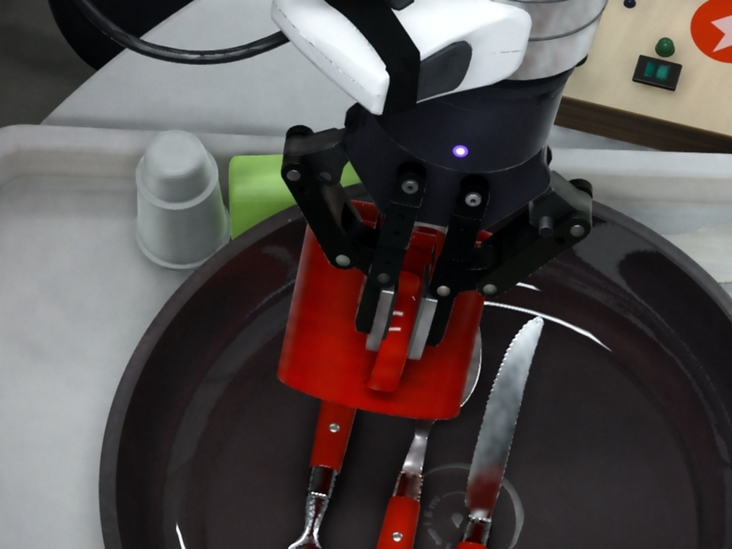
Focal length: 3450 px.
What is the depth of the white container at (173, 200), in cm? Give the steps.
Actual size ≈ 4.0 cm
Endpoints: (137, 200), (222, 200)
Size in pixels = 222 - 137 = 85 px
Distance from the camera = focal length · actual size / size in pixels = 3450 · 4.0 / 85 = 162.4 cm
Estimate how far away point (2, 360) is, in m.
1.620
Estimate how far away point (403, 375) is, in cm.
145.7
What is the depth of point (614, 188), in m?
1.660
